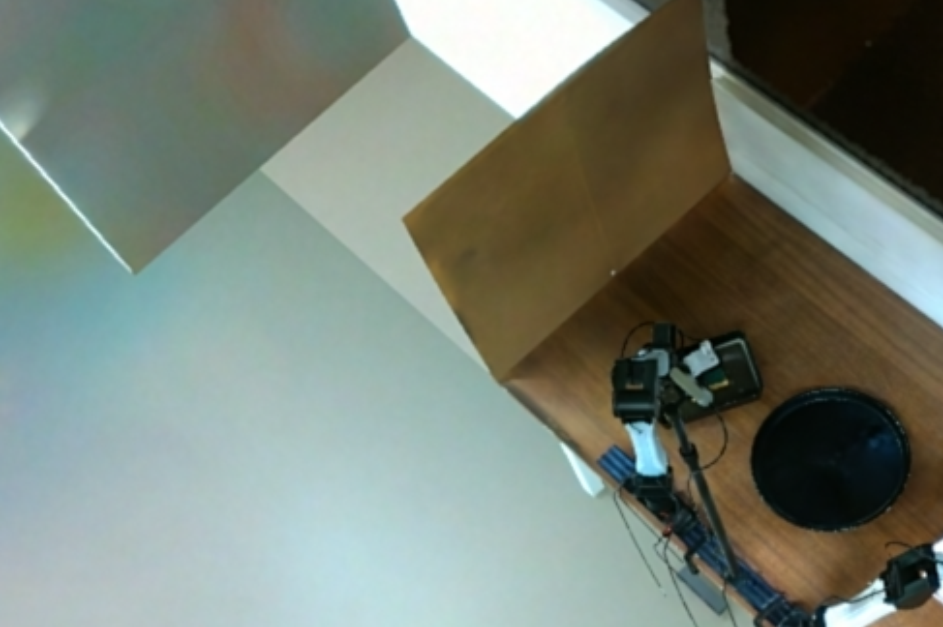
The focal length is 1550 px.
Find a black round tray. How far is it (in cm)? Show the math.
Position in the image: (866, 457)
Edge pixels: (749, 459), (912, 459)
Span in pixels = 912 - 749 = 163 px
Real span ≈ 36.4 cm
Distance = focal length * real span / span in pixels = 1550 * 36.4 / 163 = 346.1 cm
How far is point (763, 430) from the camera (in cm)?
359.4
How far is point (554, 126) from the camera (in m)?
3.323
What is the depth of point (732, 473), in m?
3.582
